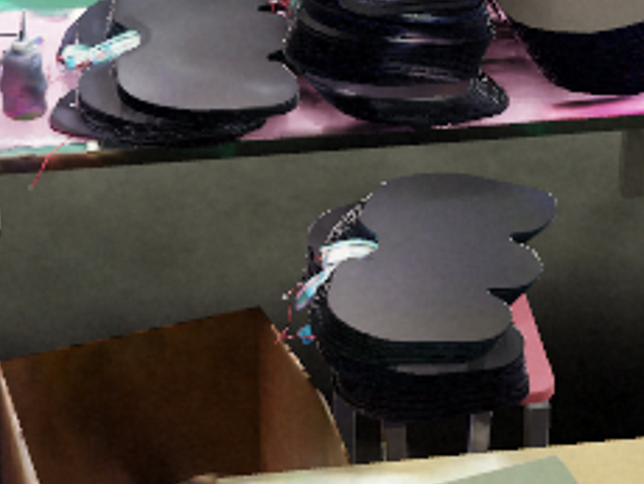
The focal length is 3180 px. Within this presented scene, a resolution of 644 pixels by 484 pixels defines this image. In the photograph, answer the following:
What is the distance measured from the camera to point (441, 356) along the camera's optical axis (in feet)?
13.74

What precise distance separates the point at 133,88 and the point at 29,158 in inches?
7.00

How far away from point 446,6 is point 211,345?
2.209 feet

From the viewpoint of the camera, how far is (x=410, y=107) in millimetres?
4527

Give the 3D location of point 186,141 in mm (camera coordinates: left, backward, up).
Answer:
(193, -4518, 143)

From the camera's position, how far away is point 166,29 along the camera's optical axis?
15.271ft

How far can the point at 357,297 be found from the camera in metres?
4.26

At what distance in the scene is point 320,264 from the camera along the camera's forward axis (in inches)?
175.33

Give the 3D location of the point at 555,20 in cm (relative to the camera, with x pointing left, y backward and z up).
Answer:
(-33.5, -457.7, 31.8)

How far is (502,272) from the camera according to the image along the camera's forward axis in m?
4.31

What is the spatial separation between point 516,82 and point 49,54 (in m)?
0.70

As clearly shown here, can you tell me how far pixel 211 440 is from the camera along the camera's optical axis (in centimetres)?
488.5

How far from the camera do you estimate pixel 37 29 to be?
188.90 inches

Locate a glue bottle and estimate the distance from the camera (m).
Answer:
[26, 85], 4.548 m

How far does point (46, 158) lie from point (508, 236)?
2.202ft
